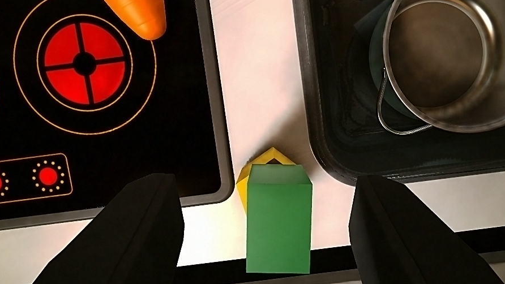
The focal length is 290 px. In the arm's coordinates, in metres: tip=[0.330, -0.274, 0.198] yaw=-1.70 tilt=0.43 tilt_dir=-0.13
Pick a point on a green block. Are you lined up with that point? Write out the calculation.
Green block: pixel (288, 216)
Spot straight below the gripper: (267, 148)
Gap right in the picture ≈ 0.008 m
Gap up in the picture ≈ -0.016 m
Picture right, in the arm's axes = (cos(yaw), sin(yaw)) = (cos(-1.70), sin(-1.70)) = (-0.129, -0.992)
Picture up, in the arm's axes = (-sin(yaw), cos(yaw)) = (0.992, -0.129)
Move = gap right × picture right + gap up × picture up = 0.008 × (-0.129, -0.992) + (-0.016) × (0.992, -0.129) = (-0.017, -0.006) m
Target = tip + move = (0.330, -0.274) + (-0.017, -0.006) = (0.313, -0.280) m
Distance to move = √((-0.017)² + (-0.006)²) = 0.018 m
Lined up (within 0.02 m)? 0.018 < 0.02, so yes
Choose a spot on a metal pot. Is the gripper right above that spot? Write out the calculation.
Metal pot: pixel (485, 54)
Spot straight below the gripper: (267, 148)
Gap right in the picture ≈ 0.184 m
Gap up in the picture ≈ 0.071 m
Picture right, in the arm's axes = (cos(yaw), sin(yaw)) = (cos(-1.70), sin(-1.70)) = (-0.129, -0.992)
Picture up, in the arm's axes = (-sin(yaw), cos(yaw)) = (0.992, -0.129)
Move = gap right × picture right + gap up × picture up = 0.184 × (-0.129, -0.992) + 0.071 × (0.992, -0.129) = (0.047, -0.192) m
Target = tip + move = (0.330, -0.274) + (0.047, -0.192) = (0.377, -0.466) m
Distance to move = √(0.047² + (-0.192)²) = 0.198 m
Lined up (within 0.02 m)? 0.198 ≥ 0.02, so no
